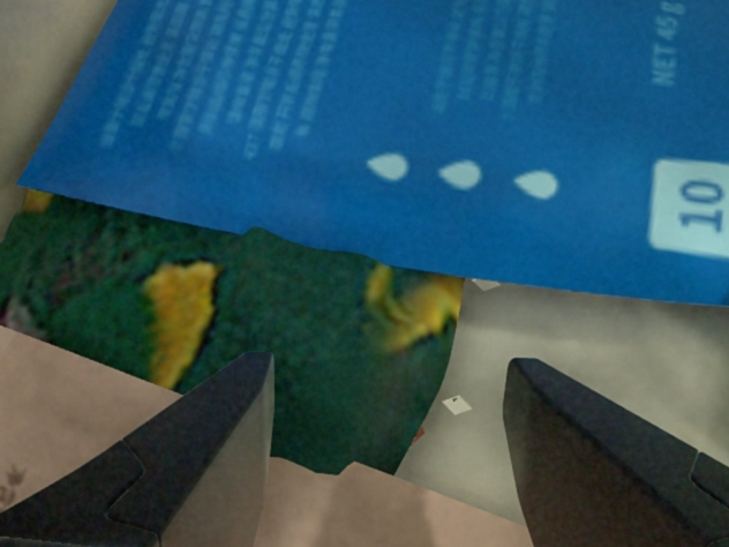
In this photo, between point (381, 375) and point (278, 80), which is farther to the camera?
point (278, 80)

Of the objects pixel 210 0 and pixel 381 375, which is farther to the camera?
pixel 210 0

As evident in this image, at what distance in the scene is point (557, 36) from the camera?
15.9 cm

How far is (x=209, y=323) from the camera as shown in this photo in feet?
0.473

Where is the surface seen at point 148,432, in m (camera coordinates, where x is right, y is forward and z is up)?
(-0.023, 0.077, -0.017)

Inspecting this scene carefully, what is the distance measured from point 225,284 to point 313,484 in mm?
44

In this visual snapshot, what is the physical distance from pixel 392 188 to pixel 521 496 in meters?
0.070

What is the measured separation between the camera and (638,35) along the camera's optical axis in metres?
0.157

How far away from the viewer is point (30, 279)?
15.2 centimetres

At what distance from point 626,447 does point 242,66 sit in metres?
0.121

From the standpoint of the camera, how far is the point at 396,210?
146mm

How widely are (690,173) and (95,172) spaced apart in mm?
121

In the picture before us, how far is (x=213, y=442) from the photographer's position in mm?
75

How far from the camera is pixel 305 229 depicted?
14.9 cm

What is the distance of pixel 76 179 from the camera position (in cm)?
15.5

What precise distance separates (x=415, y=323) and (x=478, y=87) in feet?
0.174

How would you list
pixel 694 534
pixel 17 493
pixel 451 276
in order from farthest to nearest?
pixel 451 276, pixel 17 493, pixel 694 534

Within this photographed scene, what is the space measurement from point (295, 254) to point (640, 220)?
67mm

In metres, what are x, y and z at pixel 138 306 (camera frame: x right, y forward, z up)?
(-0.046, 0.147, -0.007)

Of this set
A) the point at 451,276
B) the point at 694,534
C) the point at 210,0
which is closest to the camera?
the point at 694,534

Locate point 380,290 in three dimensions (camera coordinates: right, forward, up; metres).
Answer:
(0.003, 0.143, -0.003)

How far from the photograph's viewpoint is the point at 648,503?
0.068 metres

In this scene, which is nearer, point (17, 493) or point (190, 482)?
point (190, 482)
